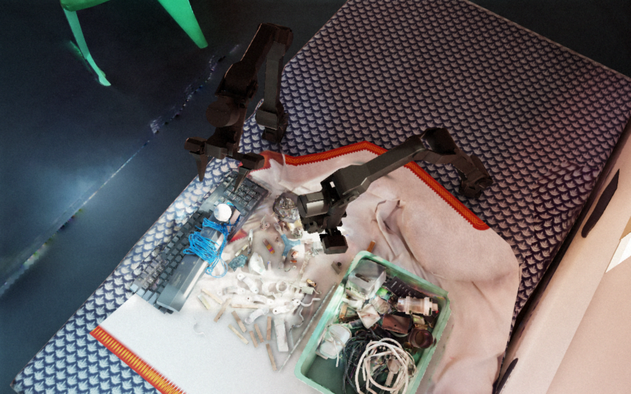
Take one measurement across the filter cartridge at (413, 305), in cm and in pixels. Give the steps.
Real size ≈ 10.2 cm
Opposite edges: (397, 304), (437, 307)
Size in the image = √((437 − 397)² + (307 − 304)²) = 40 px
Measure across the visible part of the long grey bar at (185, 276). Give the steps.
Real size ≈ 15.6 cm
Opposite edges: (166, 308), (198, 256)
Size in the image = √((198 − 166)² + (308 − 256)²) = 61 px
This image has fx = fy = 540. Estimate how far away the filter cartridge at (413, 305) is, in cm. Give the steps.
Distance = focal length × real size / size in the image = 540 × 10.2 / 40 = 137.7 cm
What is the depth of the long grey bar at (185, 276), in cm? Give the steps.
Distance = focal length × real size / size in the image = 540 × 15.6 / 61 = 138.1 cm
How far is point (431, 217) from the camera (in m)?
1.559
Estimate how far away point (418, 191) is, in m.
1.609
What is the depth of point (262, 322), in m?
1.438
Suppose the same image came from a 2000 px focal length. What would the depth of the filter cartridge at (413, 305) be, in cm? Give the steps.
Distance = focal length × real size / size in the image = 2000 × 10.2 / 40 = 510.0 cm
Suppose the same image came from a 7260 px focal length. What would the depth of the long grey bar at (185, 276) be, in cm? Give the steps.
Distance = focal length × real size / size in the image = 7260 × 15.6 / 61 = 1856.7 cm
